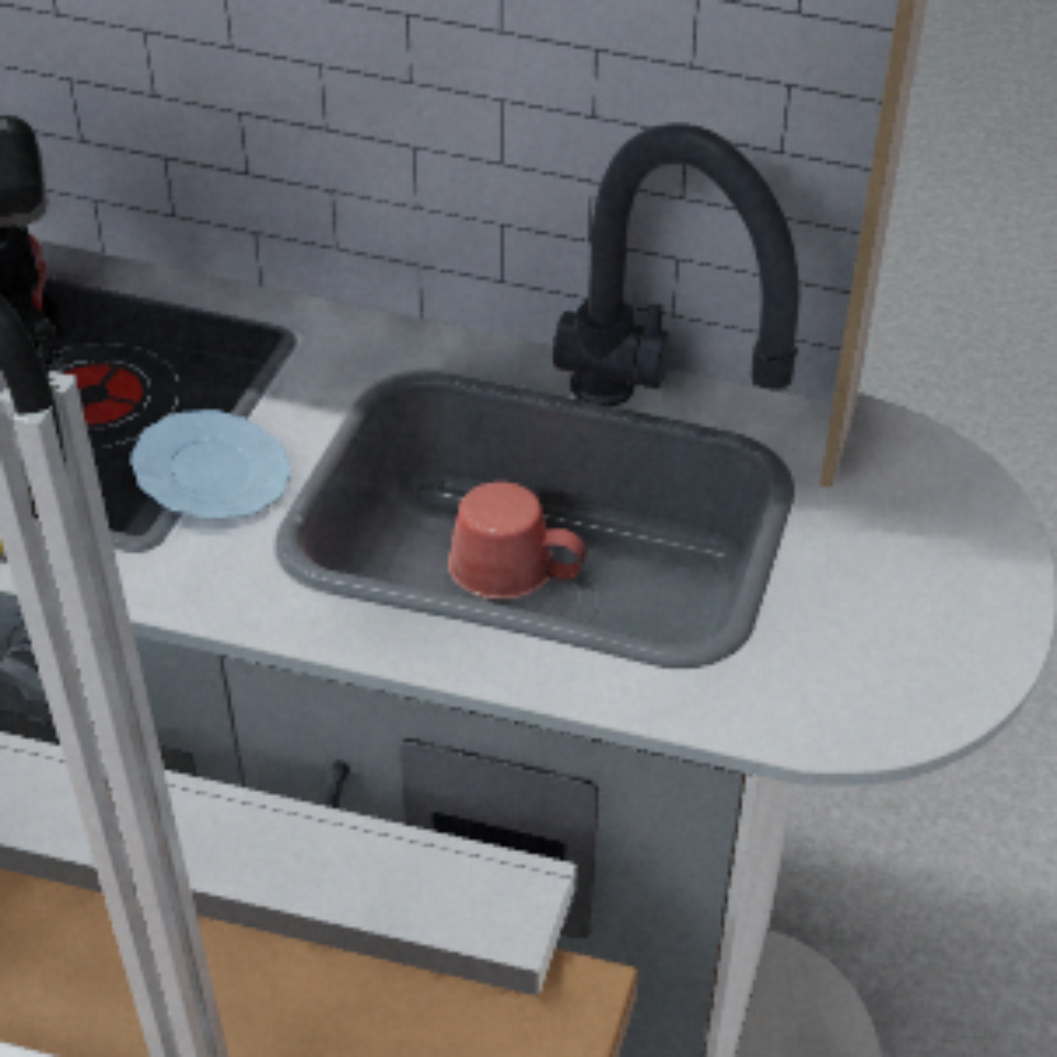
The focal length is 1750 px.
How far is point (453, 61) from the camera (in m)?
0.897
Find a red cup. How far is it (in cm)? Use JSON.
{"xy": [523, 558], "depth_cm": 93.9}
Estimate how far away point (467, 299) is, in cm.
100.0
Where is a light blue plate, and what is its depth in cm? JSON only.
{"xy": [204, 449], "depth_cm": 91.2}
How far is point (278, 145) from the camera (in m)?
0.957
